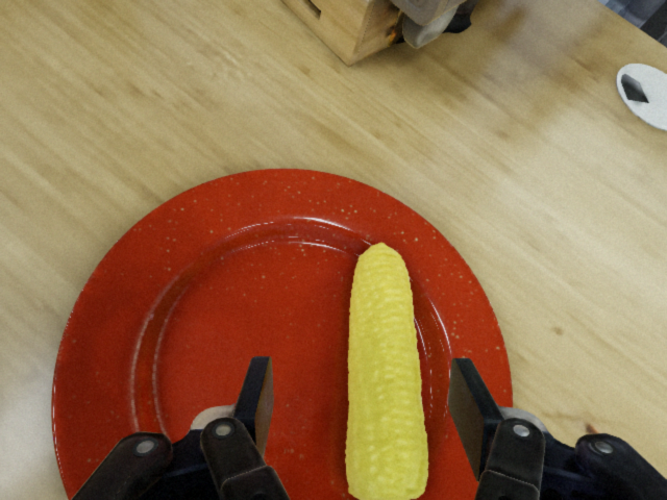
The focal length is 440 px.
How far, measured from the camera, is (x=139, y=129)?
0.32 metres

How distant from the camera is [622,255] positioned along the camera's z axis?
0.37 metres

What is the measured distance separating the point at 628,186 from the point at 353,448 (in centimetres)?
35.1

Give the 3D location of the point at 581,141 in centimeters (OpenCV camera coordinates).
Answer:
(23.1, -10.2, 41.6)

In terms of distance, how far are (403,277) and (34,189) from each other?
0.24m

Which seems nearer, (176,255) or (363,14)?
(176,255)

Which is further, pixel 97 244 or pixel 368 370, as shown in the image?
pixel 97 244

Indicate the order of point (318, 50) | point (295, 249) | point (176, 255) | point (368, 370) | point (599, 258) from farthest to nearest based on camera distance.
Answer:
point (318, 50)
point (599, 258)
point (295, 249)
point (176, 255)
point (368, 370)

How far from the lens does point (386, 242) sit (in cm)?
30.6

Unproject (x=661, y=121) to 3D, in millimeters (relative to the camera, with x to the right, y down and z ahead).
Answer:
(332, -130, 450)

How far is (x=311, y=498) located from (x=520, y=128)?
0.35 metres

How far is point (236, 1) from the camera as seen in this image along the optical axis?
1.288 feet

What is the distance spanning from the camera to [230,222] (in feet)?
0.94

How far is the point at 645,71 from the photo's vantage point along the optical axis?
18.94 inches

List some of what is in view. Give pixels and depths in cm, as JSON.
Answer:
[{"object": "yellow corn", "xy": [384, 296], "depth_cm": 26.1}]

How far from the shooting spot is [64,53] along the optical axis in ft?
1.09

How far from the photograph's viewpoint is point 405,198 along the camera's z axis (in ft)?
1.13

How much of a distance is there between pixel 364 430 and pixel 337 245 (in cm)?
12.6
